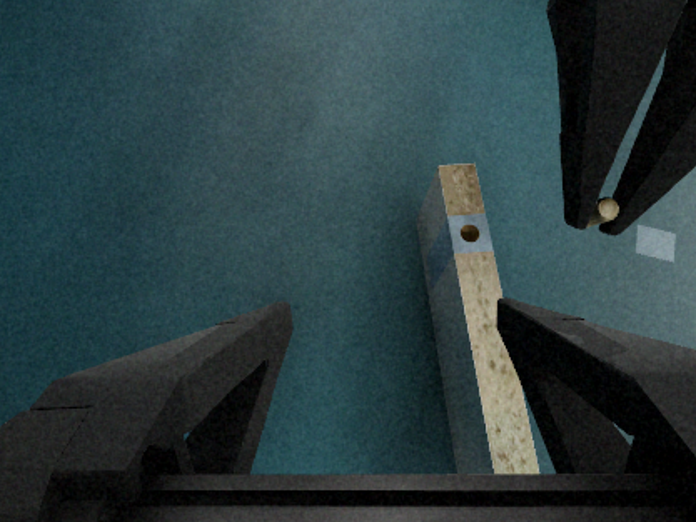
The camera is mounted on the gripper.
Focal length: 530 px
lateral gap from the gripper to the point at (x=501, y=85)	Right by 6.5 centimetres.
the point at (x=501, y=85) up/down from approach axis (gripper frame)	Up by 3.7 centimetres.
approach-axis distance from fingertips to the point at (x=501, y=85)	19.4 centimetres.
